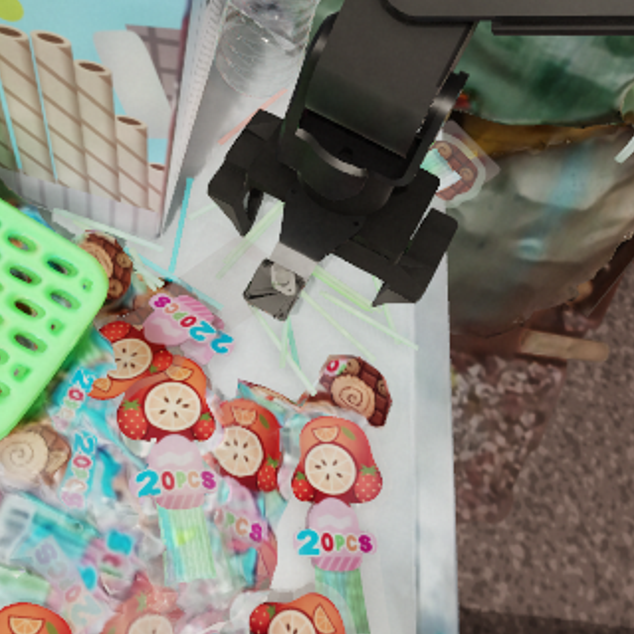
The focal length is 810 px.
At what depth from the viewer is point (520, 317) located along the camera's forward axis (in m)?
1.001

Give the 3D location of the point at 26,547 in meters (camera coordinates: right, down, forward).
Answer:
(-0.152, 0.121, 0.409)

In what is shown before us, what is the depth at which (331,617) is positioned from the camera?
463mm

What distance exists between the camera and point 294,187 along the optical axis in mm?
470

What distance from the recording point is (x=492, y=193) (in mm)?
862

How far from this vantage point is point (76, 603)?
405mm

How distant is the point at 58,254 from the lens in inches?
18.78

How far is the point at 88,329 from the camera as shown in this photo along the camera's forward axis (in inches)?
18.75

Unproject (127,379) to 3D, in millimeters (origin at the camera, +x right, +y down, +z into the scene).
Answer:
(-113, 38, 473)

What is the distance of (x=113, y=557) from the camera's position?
0.429 m

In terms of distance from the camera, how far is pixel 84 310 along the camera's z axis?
465 mm

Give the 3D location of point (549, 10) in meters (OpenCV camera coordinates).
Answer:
(0.094, -0.125, 0.348)
